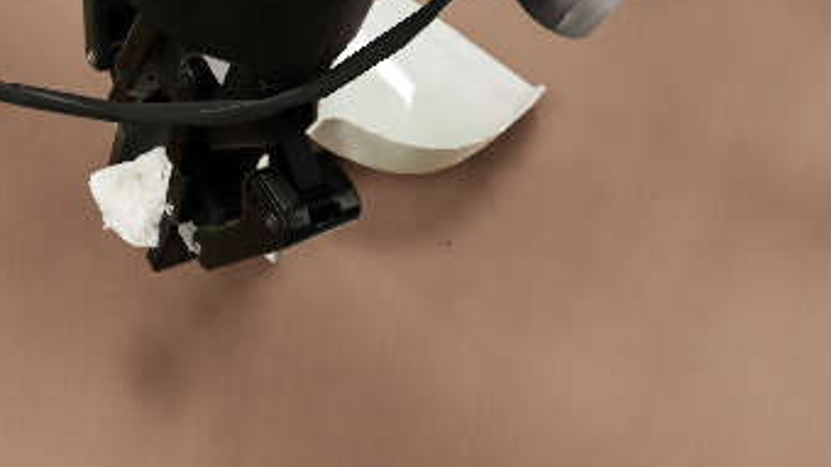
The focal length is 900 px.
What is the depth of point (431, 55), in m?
0.695
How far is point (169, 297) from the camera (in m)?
0.569
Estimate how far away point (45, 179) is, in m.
0.590
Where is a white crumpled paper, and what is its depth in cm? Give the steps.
Position in the image: (130, 187)
Edge pixels: (127, 164), (152, 246)
Apparent size = sqrt((152 - 127)^2 + (246 - 164)^2) = 86 px
True size ≈ 3.1 cm
Distance = focal length * true size / apparent size = 900 * 3.1 / 86 = 32.4 cm
